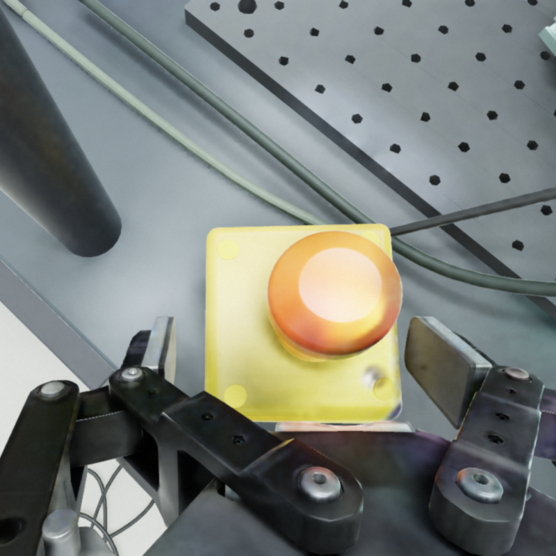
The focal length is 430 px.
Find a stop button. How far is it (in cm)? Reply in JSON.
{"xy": [319, 299], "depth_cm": 12.0}
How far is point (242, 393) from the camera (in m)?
0.15
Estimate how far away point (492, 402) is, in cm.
9.4
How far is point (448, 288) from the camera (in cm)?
21.4
